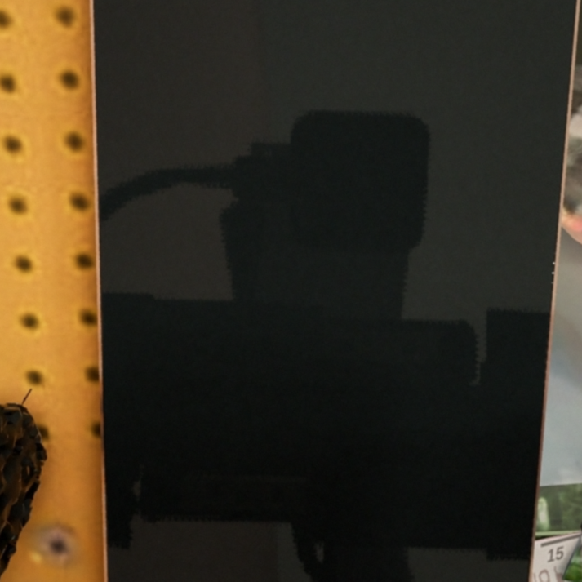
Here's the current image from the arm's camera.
> How far past the fingertips, in the pointing direction, is point [312, 237], in centimetres? Roughly is fine.
1 cm.
> For alignment with point [517, 343], would you move the gripper left or right?
1) left
2) right
2
> Is 3 cm more than the distance from the fingertips to point [304, 117]?
1) Yes
2) No
2
> Before grasping, in my camera's picture, do I need to go up or down to point straight at point [517, 343]?
1) up
2) down
1
